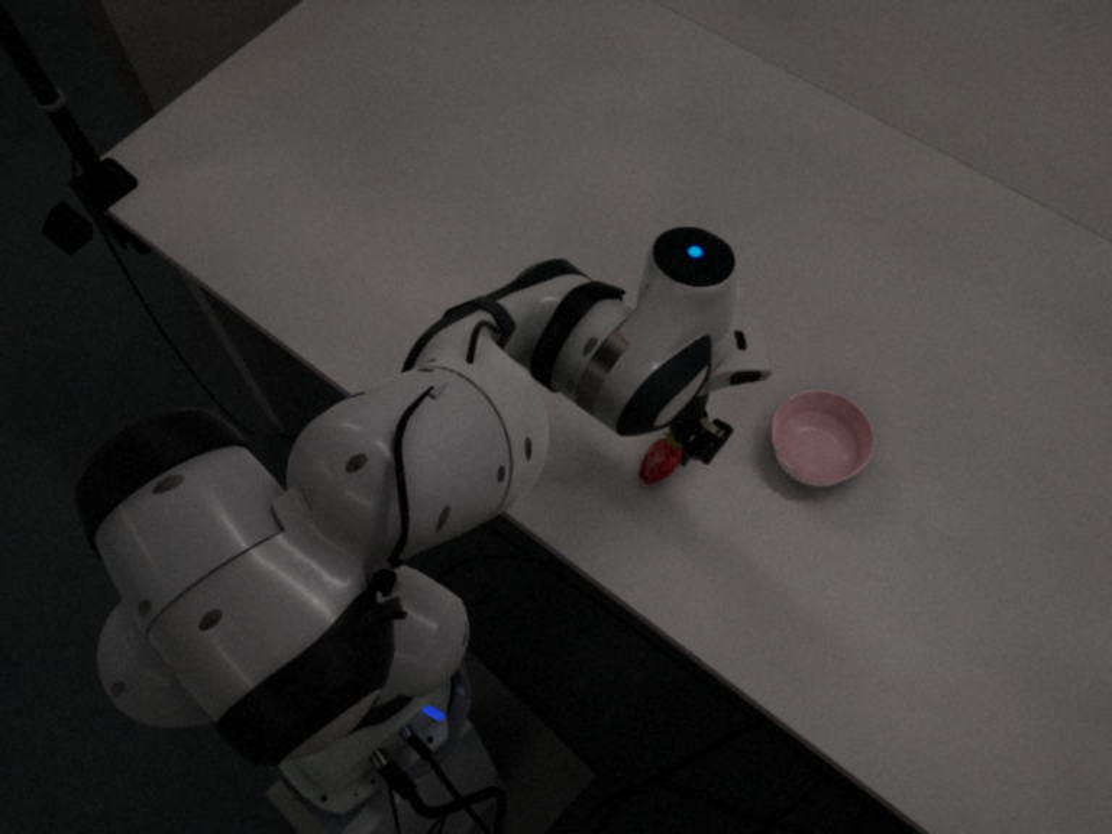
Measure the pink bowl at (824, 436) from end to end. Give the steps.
Physical size ≈ 12.0 cm
Endpoints: (799, 392), (843, 480)
Size in the image = sqrt((843 - 799)^2 + (480 - 392)^2) = 98 px
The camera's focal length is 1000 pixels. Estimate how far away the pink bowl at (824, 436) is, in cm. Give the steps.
Depth = focal length * physical size / size in the image = 1000 * 12.0 / 98 = 122.4 cm
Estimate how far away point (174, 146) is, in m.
1.45
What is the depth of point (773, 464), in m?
1.20
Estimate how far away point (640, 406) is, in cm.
81.5
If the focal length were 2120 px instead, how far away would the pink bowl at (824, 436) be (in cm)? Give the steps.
Depth = focal length * physical size / size in the image = 2120 * 12.0 / 98 = 259.6 cm
